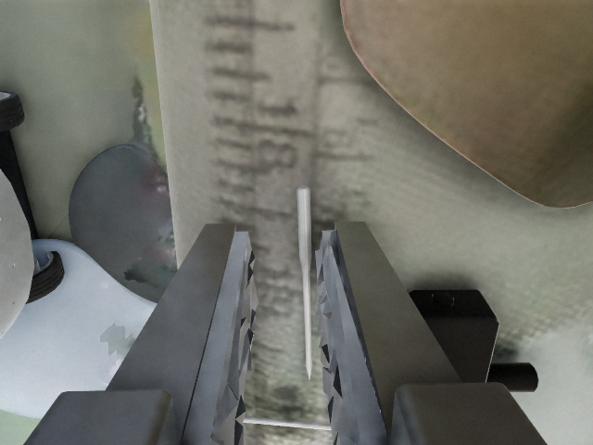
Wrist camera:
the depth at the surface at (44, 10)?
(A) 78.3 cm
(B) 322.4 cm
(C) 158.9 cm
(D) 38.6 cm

(A) 78.3 cm

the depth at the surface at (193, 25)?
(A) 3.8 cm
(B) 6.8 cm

(B) 6.8 cm

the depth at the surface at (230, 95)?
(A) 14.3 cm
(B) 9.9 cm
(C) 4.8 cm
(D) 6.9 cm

(D) 6.9 cm

